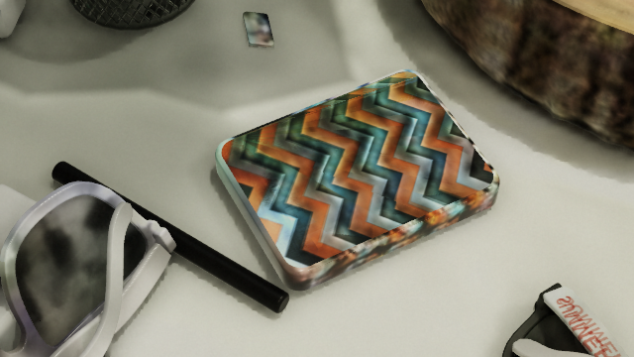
What's the z-distance of the small rectangular block seen at x=257, y=31 from the camera? I'd say 59.4 cm.
Need depth of pixel x=313, y=204 from the camera. Estimated at 51.3 cm.
Measure the small rectangular block seen at x=257, y=31 to pixel x=198, y=86, straight line. Straight line: 4.4 cm.
Give me the depth of pixel x=588, y=148. Around 55.1 cm.
Depth estimate for pixel x=73, y=252, please. Around 48.2 cm.
